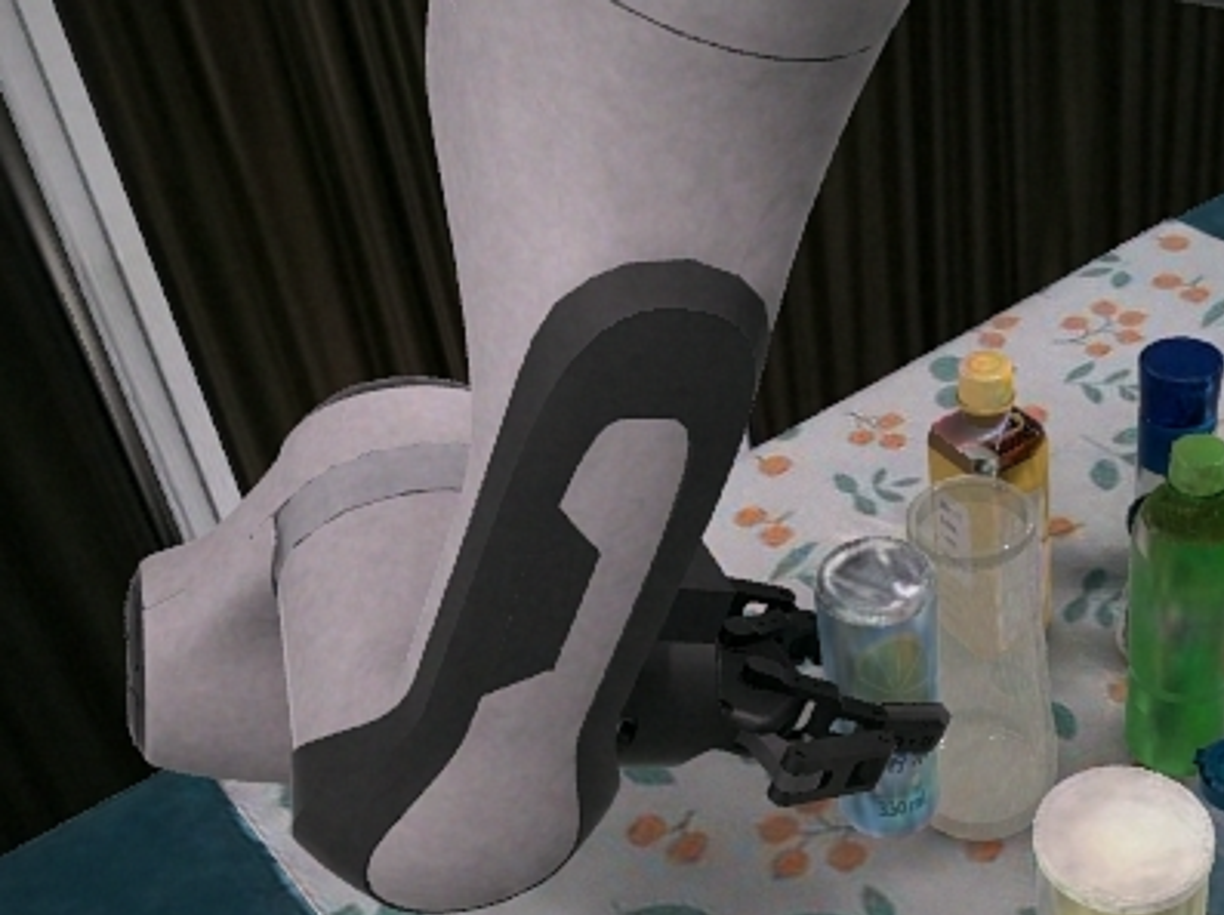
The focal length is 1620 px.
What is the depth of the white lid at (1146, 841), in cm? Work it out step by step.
Actual size ~ 7.9 cm
Endpoints: (1033, 841), (1213, 841)
Size in pixels = 1213 - 1033 = 180 px
Distance from the camera = focal length * actual size / size in pixels = 1620 * 7.9 / 180 = 71.1 cm
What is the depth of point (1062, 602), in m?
1.033
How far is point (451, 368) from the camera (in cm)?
137.2
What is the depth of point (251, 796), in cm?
96.6
